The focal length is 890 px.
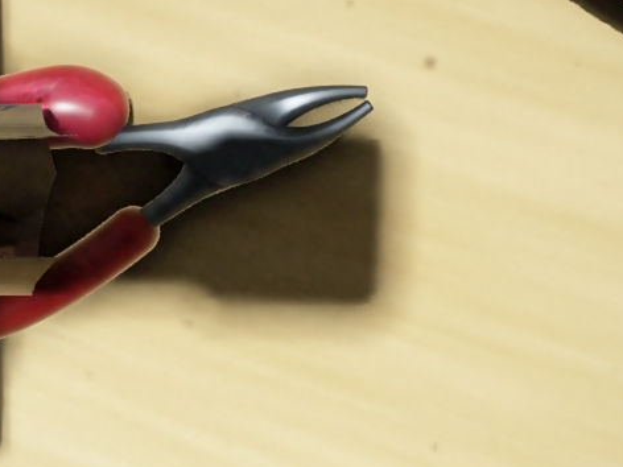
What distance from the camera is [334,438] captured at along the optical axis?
238 mm

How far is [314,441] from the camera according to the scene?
0.781 ft

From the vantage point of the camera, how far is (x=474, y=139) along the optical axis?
0.745ft

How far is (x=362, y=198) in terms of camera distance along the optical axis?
230mm

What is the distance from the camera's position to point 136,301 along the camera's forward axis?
235mm

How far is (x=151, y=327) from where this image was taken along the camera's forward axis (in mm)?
236

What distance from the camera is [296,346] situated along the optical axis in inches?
9.25

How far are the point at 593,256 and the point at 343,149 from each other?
2.64 inches

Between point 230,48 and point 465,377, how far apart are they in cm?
10.4

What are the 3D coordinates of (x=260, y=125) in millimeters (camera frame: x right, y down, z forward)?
(-13, -26, 216)

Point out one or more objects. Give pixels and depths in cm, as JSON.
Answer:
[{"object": "red handled pliers", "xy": [93, 98], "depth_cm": 20.6}]

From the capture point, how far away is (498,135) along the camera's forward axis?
227 millimetres

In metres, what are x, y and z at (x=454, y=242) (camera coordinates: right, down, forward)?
(0.036, 0.002, 0.230)

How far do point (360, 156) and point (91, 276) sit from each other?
7.4 centimetres

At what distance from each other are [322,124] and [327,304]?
4.7cm
